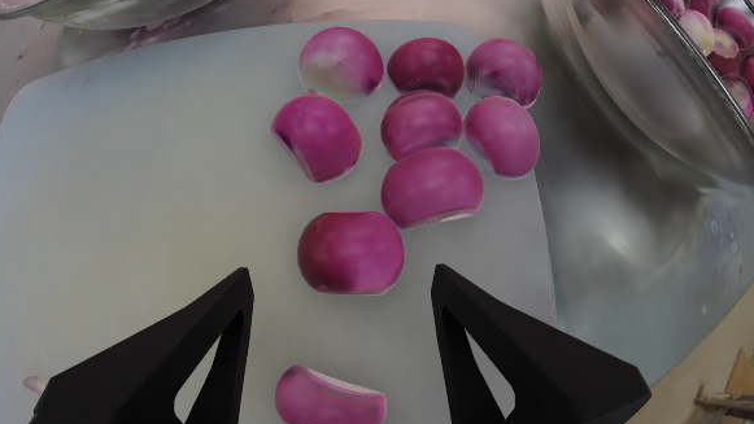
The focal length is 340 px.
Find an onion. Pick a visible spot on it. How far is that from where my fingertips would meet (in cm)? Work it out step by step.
Where the fingertips would meet: at (342, 281), depth ≈ 11.5 cm
Onion: at (371, 244), depth ≈ 14.0 cm
Forward = object depth - fingertip depth = 14.0 - 11.5 = 2.5 cm
Right of the fingertips ≈ 1.2 cm
Down from the fingertips ≈ -0.9 cm
Distance = √(forward² + right² + down²) = √(2.5² + 1.2² + (-0.9)²) = 2.9 cm
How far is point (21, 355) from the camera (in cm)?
14.1
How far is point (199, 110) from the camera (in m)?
0.184
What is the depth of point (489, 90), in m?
0.174
